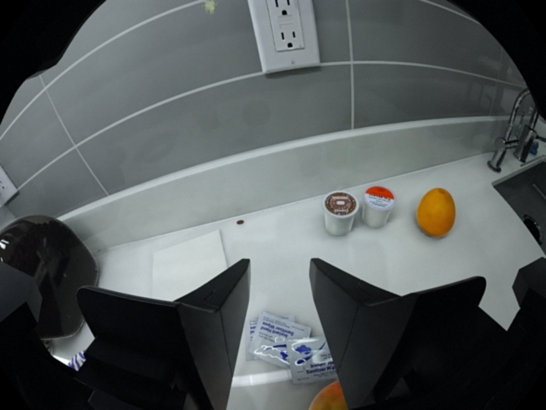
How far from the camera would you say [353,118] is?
0.28m

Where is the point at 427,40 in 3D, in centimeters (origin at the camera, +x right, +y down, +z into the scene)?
(22.6, -24.1, 19.7)

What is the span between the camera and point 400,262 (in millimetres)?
244

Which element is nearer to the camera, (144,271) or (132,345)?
(132,345)

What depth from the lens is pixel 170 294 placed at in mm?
265

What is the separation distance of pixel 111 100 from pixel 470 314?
0.34 meters

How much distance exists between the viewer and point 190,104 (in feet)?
0.76

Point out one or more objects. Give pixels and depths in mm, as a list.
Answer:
- pod [337, 201]: 272 mm
- wipe packet [264, 335]: 211 mm
- yellow-orange fruit [432, 221]: 236 mm

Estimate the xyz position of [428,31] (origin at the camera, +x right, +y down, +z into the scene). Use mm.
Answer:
(226, -252, 186)

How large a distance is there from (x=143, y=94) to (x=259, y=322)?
302mm

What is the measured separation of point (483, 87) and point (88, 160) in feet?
2.40

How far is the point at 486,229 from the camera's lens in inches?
9.26

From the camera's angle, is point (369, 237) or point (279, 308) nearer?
point (279, 308)

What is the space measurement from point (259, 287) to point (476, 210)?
0.39m

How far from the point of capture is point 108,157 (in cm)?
24.6

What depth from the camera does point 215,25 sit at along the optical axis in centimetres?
17.2

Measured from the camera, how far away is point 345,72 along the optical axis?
0.23 m

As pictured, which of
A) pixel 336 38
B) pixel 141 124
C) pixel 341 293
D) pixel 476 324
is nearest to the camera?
pixel 476 324
